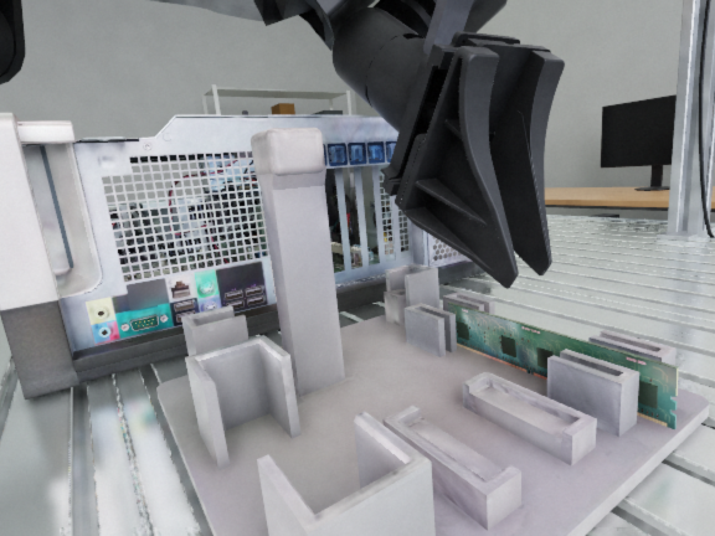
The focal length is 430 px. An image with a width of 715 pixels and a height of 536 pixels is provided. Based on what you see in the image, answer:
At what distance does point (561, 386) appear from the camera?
0.20 m

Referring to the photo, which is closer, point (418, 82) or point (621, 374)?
point (621, 374)

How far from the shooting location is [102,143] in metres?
0.30

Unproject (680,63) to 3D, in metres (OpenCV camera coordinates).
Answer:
(0.429, -0.271, 0.543)

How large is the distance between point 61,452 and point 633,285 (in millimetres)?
447

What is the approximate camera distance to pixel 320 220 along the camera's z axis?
0.754 ft

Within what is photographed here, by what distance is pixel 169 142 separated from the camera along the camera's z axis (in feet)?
1.04

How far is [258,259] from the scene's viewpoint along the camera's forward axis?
0.36m

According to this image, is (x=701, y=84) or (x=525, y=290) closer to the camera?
(x=525, y=290)

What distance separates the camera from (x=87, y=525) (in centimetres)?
19.3

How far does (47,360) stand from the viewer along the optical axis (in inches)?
11.38

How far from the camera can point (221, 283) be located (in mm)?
350

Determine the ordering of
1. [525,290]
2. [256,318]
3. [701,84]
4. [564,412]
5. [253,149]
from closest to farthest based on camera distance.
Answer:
[564,412] < [253,149] < [256,318] < [525,290] < [701,84]

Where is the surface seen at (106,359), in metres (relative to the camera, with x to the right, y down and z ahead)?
(-0.170, 0.062, 0.306)

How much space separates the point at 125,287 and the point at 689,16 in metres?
0.71

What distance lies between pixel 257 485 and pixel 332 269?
11.0 cm

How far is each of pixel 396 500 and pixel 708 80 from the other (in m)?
0.67
